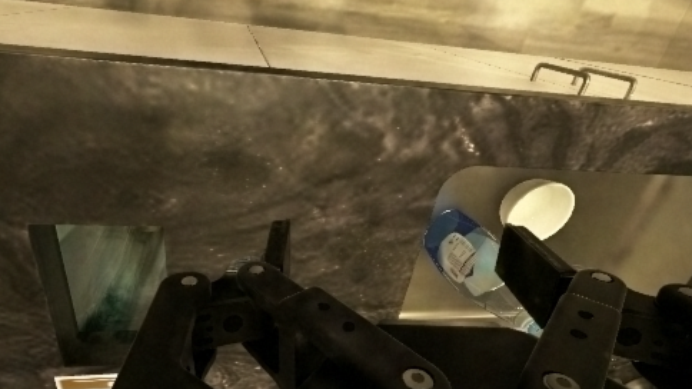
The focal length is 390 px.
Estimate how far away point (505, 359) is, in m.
0.085
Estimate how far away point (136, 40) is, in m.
0.550
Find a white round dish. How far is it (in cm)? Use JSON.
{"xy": [526, 206], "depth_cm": 69.1}
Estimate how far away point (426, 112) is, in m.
0.430
